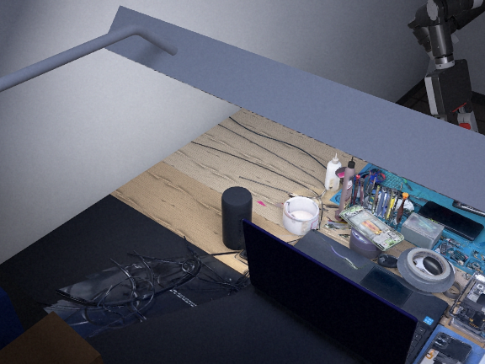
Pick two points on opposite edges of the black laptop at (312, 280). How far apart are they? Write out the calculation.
True size ~ 44.7 cm
Opposite edges: (245, 243), (424, 342)
Apparent size = sqrt((424 - 245)**2 + (342 - 243)**2) = 205 px
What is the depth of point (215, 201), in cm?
150.5
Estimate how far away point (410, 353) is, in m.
1.090
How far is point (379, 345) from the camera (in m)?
0.998
